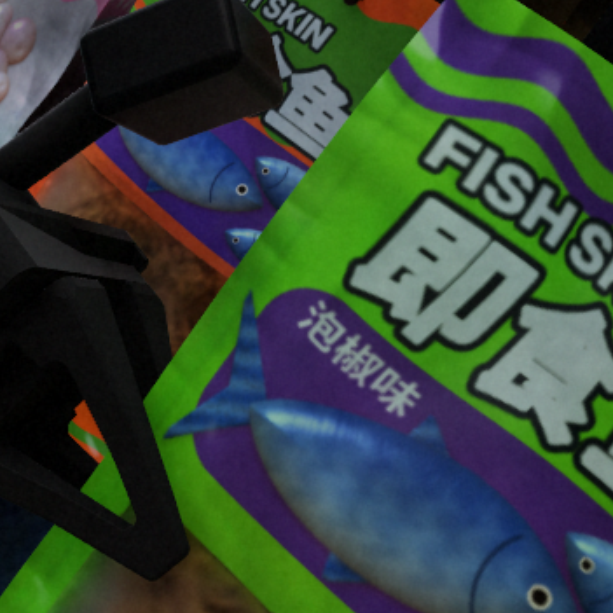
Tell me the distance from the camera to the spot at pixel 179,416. That's 232 millimetres.
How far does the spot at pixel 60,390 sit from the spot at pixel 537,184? Best guess: 144 millimetres.
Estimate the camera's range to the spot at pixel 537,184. The depth is 218 millimetres.
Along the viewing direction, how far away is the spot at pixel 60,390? Roughly 253 millimetres from the viewpoint.
